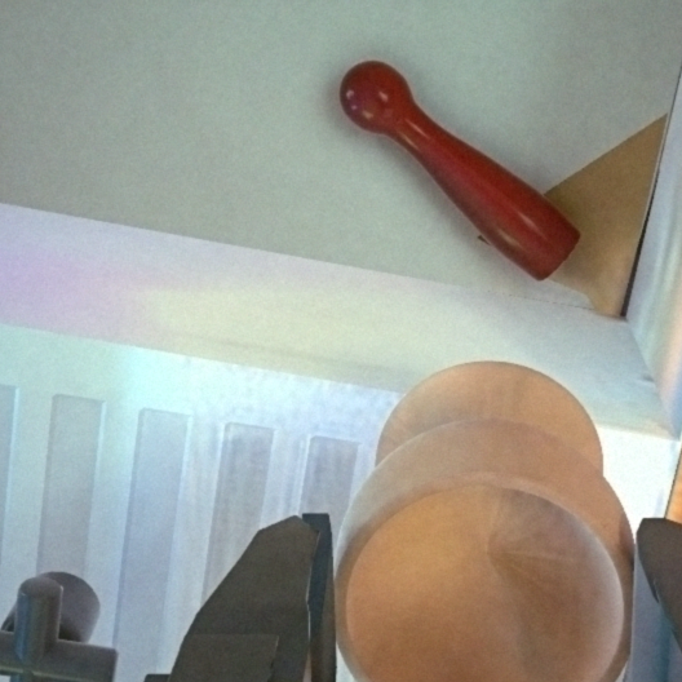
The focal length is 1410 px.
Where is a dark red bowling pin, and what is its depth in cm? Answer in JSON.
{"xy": [486, 190], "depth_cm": 36.0}
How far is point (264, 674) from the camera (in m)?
0.169
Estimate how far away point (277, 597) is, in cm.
18.7
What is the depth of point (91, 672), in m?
0.289
